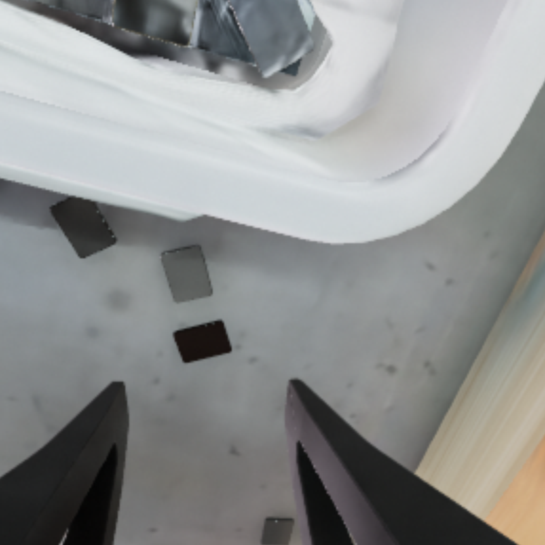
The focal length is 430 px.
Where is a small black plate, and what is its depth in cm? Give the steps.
Location: (209, 335)
Edge pixels: (178, 347), (227, 335)
Span in the image = √((227 − 178)² + (347 − 335)²) = 50 px
Physical span ≈ 1.8 cm
Depth = focal length × physical span ÷ span in the image = 430 × 1.8 ÷ 50 = 15.5 cm
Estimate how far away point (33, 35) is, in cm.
9.4
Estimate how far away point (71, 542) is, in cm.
8.7
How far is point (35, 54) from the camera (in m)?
0.093
